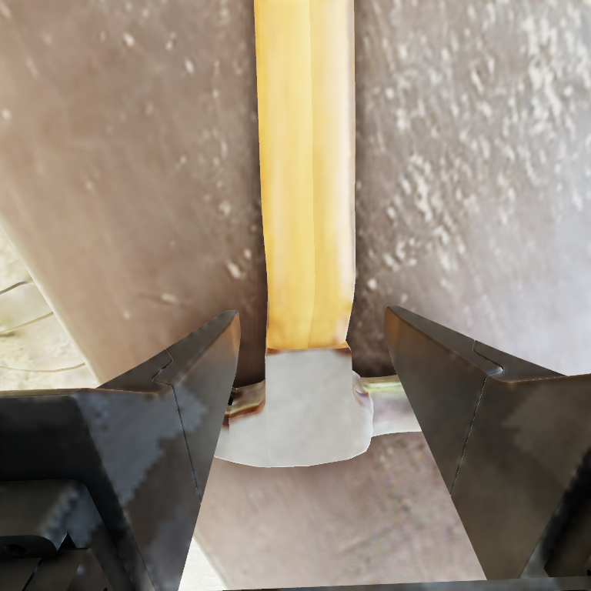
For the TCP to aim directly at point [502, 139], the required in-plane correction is 2.9 inches right and 2.4 inches up.
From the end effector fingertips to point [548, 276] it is 4.2 inches.
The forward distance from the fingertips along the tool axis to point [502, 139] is 1.4 inches.
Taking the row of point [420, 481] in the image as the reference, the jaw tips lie above it.
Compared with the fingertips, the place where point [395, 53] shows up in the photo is higher.
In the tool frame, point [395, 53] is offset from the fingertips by 1.2 inches right, 3.5 inches up and 1.6 inches forward.
